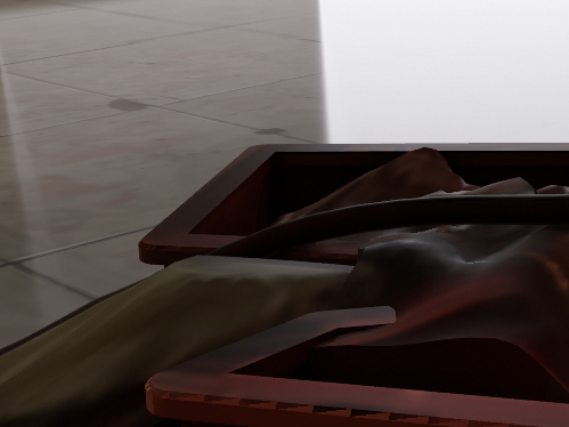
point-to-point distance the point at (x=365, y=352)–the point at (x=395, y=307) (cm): 3.0
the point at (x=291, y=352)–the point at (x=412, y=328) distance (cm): 3.5
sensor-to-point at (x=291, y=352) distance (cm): 39.8
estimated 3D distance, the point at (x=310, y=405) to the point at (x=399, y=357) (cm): 4.4
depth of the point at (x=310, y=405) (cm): 35.7
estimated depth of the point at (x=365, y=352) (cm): 39.6
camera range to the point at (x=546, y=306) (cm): 40.2
